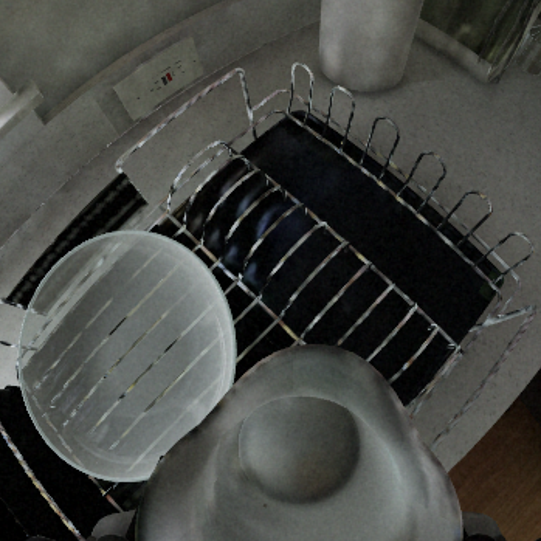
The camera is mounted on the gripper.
Q: I'd like the distance from the camera to the clear glass container located at (535,39).
A: 423 mm
Q: I'd like the distance from the camera to point (490,296).
A: 327 mm
Q: I'd like the distance from the camera to the bowl located at (92,425).
A: 267 mm
Q: I'd like the distance from the camera to point (343,490).
A: 192 mm
Q: I'd like the distance from the camera to the dish rack located at (310,219).
A: 370 mm
Q: I'd like the distance from the camera to point (227,487).
A: 164 mm
Q: From this vantage point, how far off is point (101,120)?
A: 452 mm
Q: Answer this for the image: point (484,445) closer to the camera than point (6,464)?
A: no
